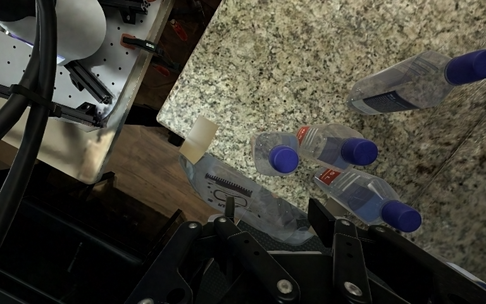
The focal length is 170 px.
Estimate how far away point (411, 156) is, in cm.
33.9
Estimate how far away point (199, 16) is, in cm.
49.3
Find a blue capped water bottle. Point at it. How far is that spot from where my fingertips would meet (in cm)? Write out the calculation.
Where the fingertips would meet: pixel (270, 204), depth ≈ 16.6 cm
Blue capped water bottle: pixel (370, 198), depth ≈ 22.5 cm
Ahead = object depth - fingertip depth = 22.5 - 16.6 = 5.9 cm
Right of the fingertips ≈ 14.1 cm
Down from the fingertips ≈ 1.0 cm
Distance = √(ahead² + right² + down²) = √(5.9² + 14.1² + 1.0²) = 15.3 cm
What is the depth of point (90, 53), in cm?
36.5
